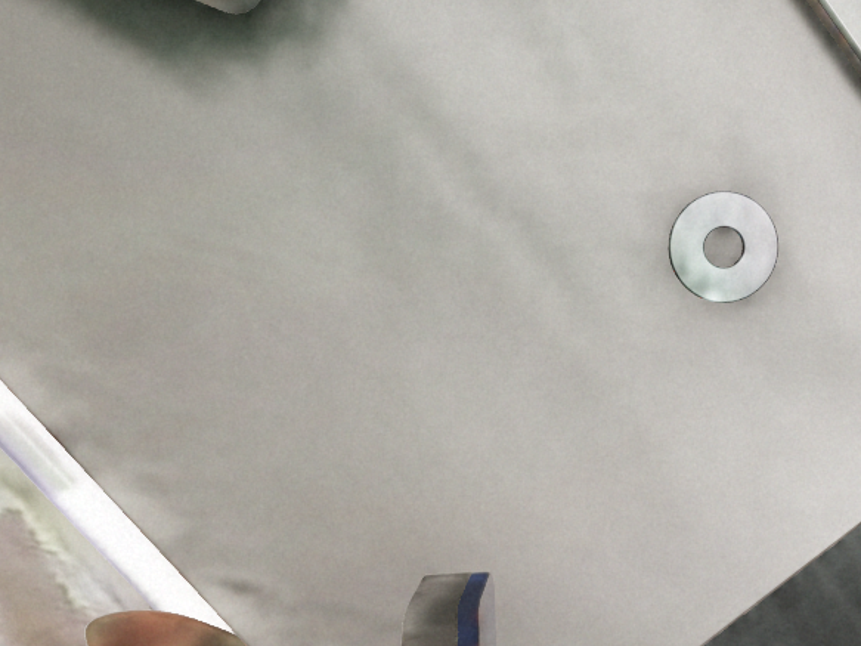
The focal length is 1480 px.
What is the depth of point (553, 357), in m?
0.262
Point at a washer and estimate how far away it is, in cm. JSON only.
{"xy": [699, 209], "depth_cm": 25.6}
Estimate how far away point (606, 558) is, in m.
0.269
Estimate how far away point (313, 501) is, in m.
0.266
